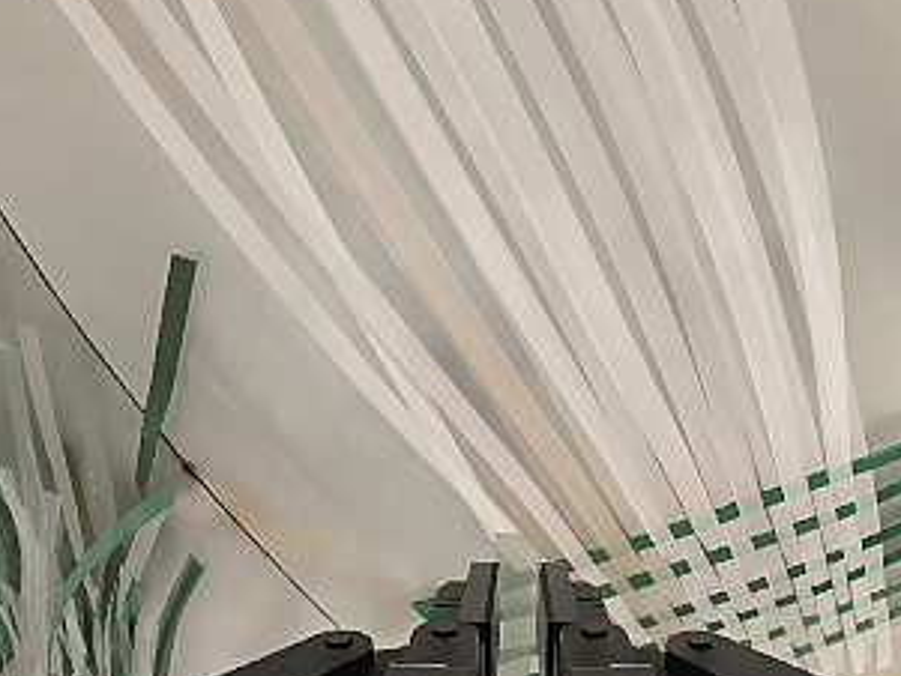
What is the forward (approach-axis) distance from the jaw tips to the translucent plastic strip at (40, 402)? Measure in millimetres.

65 millimetres

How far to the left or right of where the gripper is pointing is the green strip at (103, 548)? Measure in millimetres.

182 millimetres to the left

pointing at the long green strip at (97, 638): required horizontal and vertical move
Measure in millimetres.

226 millimetres to the left; 88 millimetres down

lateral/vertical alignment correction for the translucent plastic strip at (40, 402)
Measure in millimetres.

184 millimetres to the left; 45 millimetres up

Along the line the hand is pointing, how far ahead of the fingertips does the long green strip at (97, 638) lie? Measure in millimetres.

130 millimetres

